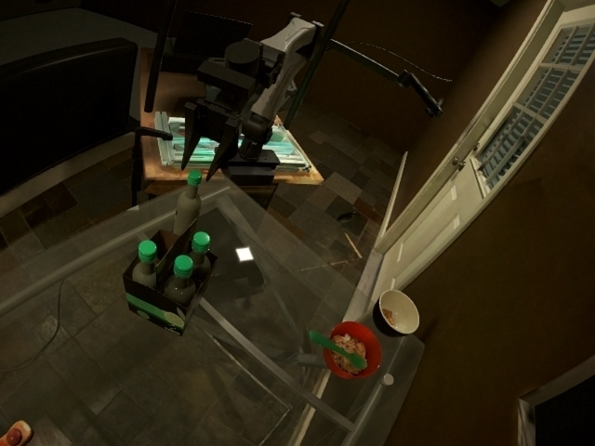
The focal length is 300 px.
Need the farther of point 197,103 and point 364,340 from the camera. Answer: point 364,340
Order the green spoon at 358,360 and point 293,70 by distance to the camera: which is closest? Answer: green spoon at 358,360
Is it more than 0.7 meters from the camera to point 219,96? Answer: No.
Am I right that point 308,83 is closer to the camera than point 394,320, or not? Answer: No.
